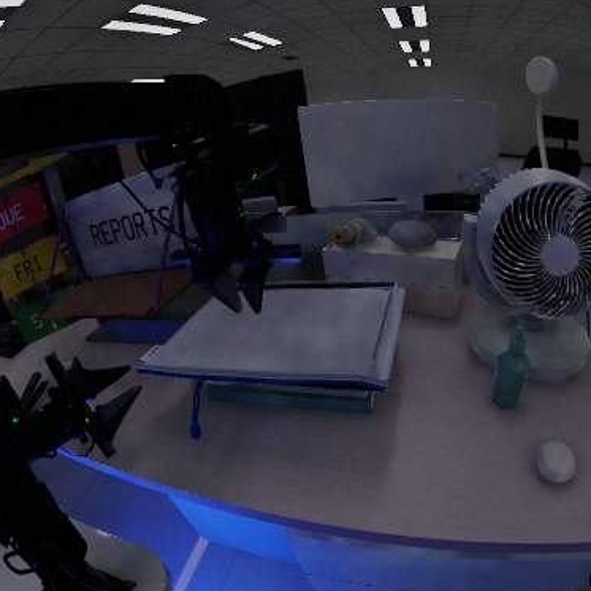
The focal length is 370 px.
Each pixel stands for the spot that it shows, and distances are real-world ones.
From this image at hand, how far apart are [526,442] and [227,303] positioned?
0.405 metres

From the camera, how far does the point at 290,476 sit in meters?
0.387

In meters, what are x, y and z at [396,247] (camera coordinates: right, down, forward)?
(0.187, -0.092, 0.669)

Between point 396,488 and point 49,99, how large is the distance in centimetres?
46.9

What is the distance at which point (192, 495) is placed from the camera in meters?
0.387

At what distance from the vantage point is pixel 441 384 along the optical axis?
0.477 m

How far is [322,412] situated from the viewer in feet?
1.554

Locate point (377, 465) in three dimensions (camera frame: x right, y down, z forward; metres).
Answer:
(0.092, 0.191, 0.378)

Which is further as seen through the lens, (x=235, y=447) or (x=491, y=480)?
(x=235, y=447)

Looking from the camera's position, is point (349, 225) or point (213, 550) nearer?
point (349, 225)

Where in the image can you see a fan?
(547, 252)

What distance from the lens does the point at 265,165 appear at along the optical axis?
1.258 ft

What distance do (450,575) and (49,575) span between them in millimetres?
450

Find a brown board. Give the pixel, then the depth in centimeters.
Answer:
[105,290], 70.4 centimeters

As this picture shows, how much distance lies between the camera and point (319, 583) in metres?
0.467

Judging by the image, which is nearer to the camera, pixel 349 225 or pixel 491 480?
pixel 491 480

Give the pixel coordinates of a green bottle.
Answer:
(507,362)

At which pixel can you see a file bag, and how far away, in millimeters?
[233,352], 447 millimeters

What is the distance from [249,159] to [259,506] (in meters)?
0.369

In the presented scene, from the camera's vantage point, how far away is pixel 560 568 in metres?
0.267

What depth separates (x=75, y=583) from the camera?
20.6 centimetres
